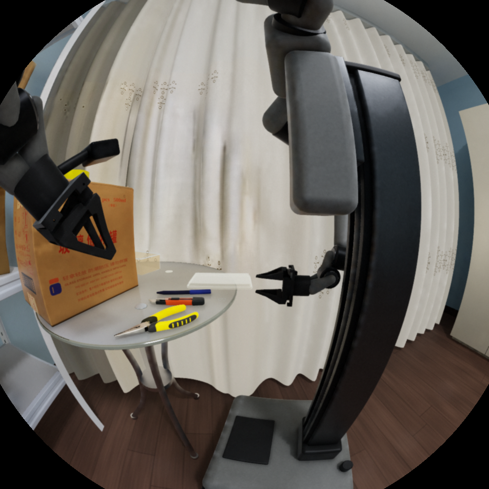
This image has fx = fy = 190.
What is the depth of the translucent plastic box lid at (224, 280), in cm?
52.0
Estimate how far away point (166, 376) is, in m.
0.553
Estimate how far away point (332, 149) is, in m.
0.212
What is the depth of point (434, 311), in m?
1.021
